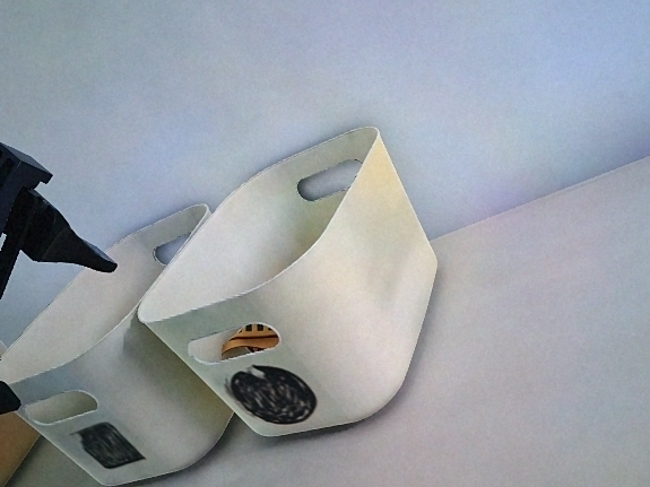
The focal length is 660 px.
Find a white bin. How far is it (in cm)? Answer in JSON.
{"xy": [347, 323], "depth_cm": 45.9}
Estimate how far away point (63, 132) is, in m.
0.684
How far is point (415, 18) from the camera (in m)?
0.568
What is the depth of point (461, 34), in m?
0.569
